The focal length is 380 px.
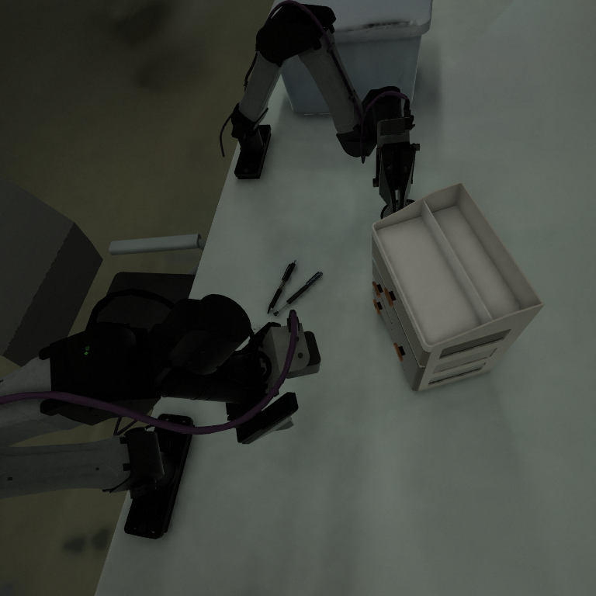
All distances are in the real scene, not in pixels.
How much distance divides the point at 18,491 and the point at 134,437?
151 millimetres

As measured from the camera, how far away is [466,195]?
584 millimetres

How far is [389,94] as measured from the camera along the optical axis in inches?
26.48

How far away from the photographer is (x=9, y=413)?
32.0cm

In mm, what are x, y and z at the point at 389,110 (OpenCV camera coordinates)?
(174, -358, 725)

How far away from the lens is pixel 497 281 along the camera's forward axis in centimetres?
54.8

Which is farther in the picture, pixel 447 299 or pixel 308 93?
pixel 308 93

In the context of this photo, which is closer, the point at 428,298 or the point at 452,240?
the point at 428,298

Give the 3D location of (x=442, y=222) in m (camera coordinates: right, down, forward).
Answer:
(0.235, -0.123, 0.615)

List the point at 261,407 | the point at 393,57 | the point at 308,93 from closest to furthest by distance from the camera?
the point at 261,407, the point at 393,57, the point at 308,93

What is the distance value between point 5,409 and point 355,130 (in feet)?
2.445

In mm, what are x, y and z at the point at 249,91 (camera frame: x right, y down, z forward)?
(-111, -473, 868)

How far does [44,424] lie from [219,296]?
18.6 cm

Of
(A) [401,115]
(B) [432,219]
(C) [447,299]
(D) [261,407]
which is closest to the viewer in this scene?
(D) [261,407]

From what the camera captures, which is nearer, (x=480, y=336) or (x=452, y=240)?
(x=480, y=336)

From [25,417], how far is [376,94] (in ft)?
2.475

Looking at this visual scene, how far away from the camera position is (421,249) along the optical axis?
59.8 centimetres

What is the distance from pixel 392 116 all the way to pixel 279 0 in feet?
1.851

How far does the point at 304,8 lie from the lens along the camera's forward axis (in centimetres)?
66.5

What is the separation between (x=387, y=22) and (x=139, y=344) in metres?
0.908

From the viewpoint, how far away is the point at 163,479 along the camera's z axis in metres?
0.640

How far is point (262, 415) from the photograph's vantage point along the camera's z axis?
44.7cm

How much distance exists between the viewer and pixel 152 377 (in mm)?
358
